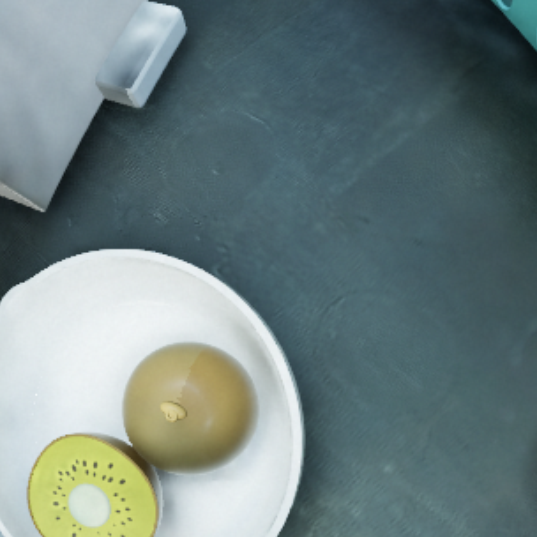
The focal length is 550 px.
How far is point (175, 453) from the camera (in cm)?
15.8
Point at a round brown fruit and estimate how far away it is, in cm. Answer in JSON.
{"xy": [173, 389], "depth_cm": 15.9}
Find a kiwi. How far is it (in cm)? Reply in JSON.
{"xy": [73, 499], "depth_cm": 15.6}
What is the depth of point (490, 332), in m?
0.198
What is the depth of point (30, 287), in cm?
16.5
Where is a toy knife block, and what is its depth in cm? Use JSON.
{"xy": [53, 50], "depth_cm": 15.8}
